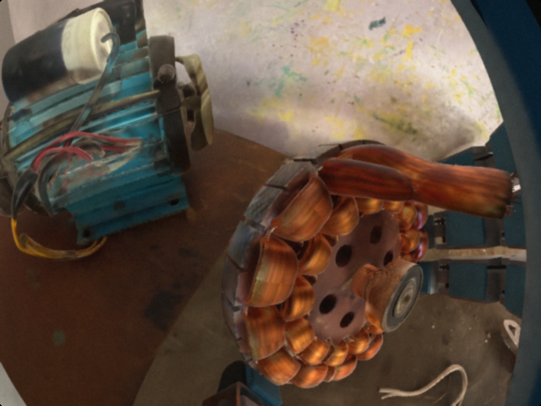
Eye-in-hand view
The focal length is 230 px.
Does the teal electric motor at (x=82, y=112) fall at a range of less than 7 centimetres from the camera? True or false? False
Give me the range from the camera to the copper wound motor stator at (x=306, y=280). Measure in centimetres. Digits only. 8.4
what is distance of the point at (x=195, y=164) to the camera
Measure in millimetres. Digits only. 246
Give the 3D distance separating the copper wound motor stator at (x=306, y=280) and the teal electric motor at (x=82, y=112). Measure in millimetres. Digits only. 140
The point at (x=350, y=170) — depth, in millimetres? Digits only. 67
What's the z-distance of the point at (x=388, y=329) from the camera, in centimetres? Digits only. 7.8
